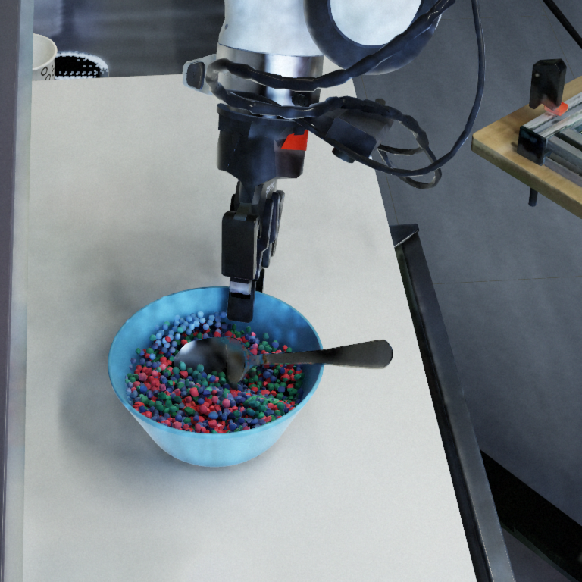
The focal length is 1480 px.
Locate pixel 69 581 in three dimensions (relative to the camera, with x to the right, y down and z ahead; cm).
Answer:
(-16.6, 21.8, 110.5)

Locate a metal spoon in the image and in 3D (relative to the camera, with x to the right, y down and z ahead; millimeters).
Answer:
(233, 360), at (-48, 58, 1233)

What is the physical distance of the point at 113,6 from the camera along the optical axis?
2074mm

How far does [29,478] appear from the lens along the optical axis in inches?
46.55

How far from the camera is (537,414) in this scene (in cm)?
245.9

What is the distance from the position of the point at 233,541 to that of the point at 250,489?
55mm

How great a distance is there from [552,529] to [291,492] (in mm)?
995

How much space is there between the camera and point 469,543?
3.977 ft

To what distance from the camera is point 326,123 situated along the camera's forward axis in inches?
45.96

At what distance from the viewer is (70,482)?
1180mm

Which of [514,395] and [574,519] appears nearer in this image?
[574,519]

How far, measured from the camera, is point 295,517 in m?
1.16

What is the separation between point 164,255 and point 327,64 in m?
0.38

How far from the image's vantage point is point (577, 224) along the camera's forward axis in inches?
112.16

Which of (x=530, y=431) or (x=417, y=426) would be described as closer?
(x=417, y=426)

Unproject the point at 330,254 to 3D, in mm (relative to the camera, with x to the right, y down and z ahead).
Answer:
(38, -35, 1403)

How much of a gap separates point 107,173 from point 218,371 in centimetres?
34.5

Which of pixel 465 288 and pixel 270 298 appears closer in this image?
pixel 270 298
